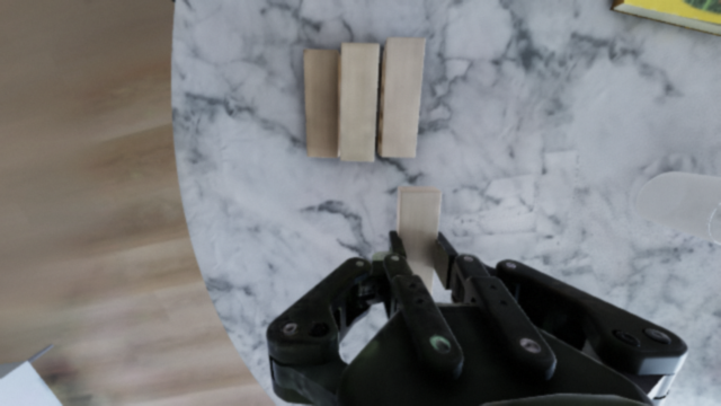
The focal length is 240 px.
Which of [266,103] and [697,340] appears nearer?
[266,103]

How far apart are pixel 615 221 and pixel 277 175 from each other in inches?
12.15

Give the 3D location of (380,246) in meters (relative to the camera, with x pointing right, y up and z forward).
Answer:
(0.019, -0.042, 0.230)

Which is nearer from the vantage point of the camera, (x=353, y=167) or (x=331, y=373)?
(x=331, y=373)

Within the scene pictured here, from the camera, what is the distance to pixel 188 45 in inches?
7.17

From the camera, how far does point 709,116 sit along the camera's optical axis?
19.2 cm

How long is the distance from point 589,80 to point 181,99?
0.321 meters

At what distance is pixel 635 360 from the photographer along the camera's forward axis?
71 millimetres

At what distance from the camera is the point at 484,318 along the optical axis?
84 millimetres

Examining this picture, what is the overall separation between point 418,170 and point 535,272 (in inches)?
4.66

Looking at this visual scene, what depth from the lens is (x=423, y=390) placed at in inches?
2.41

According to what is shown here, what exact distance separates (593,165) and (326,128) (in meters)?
0.227

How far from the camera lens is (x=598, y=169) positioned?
0.674ft

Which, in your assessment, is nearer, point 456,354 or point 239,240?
point 456,354

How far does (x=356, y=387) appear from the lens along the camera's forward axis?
0.062 m

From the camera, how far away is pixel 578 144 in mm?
200

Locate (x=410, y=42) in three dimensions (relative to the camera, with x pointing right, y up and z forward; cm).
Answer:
(3.2, 10.1, 15.1)
